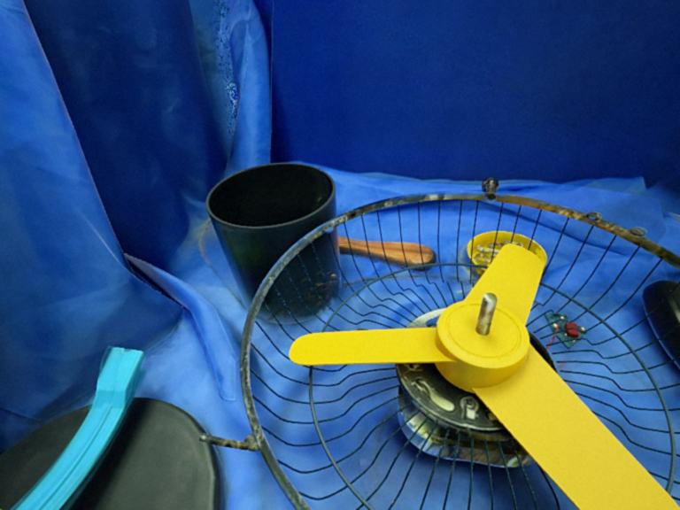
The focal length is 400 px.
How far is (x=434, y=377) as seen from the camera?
244 millimetres

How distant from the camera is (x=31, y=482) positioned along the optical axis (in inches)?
10.04

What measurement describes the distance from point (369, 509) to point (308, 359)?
85 millimetres

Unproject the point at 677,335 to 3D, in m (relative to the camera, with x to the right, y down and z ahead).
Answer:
(0.254, 0.060, 0.300)

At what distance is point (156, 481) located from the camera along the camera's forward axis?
251 mm

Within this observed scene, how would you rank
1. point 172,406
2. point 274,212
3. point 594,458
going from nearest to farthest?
point 594,458
point 172,406
point 274,212

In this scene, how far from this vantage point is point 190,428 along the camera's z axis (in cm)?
27.9

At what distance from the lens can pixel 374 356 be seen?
238 millimetres

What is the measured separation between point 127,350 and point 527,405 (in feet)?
0.85

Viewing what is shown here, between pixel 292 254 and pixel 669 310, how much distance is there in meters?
0.30

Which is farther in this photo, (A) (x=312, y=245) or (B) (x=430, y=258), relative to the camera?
(B) (x=430, y=258)

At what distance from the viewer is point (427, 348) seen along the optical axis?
24.0cm

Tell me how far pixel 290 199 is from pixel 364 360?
0.21 meters

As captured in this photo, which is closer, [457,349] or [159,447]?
[457,349]

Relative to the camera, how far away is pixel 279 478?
163 millimetres

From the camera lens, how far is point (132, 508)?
9.42 inches

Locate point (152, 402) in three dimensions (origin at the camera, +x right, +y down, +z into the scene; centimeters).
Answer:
(-13.9, 10.9, 29.6)

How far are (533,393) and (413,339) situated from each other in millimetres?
72

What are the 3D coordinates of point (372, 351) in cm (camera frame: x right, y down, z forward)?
(2.0, 5.9, 24.3)

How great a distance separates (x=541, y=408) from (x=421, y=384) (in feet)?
0.21

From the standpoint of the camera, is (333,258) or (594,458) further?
(333,258)

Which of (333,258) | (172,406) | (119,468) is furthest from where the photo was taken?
(333,258)

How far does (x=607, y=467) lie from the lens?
0.19 metres
